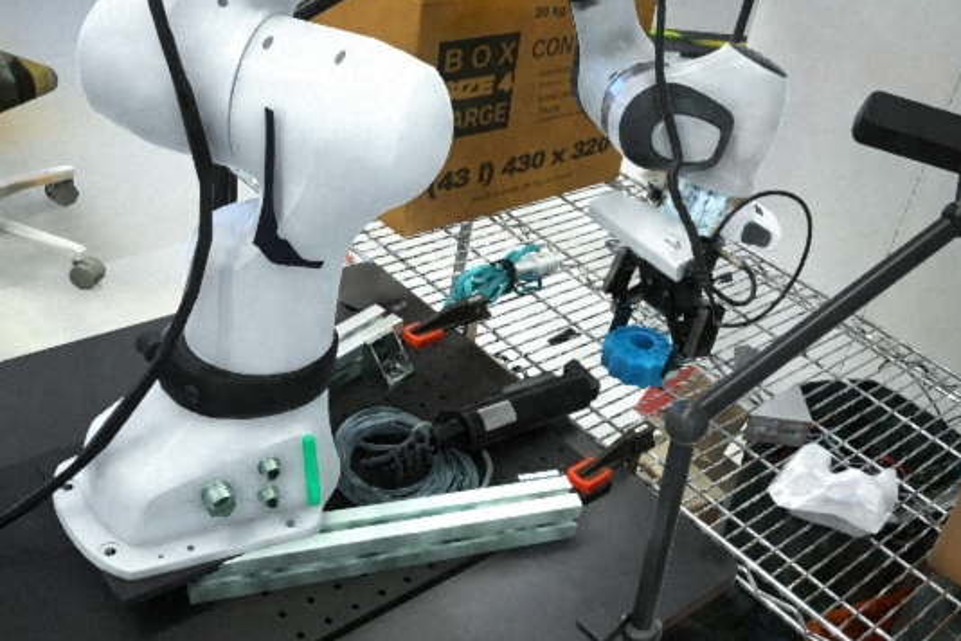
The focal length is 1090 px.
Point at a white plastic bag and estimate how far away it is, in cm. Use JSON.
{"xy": [861, 496], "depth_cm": 111.6}
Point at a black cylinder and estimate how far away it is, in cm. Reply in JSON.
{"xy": [547, 388], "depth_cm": 109.2}
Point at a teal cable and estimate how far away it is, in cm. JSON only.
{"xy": [490, 274], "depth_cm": 135.1}
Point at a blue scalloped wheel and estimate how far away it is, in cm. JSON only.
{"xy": [623, 355], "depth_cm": 117.4}
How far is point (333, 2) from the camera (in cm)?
112.5
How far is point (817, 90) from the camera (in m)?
2.187
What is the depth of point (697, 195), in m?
1.078
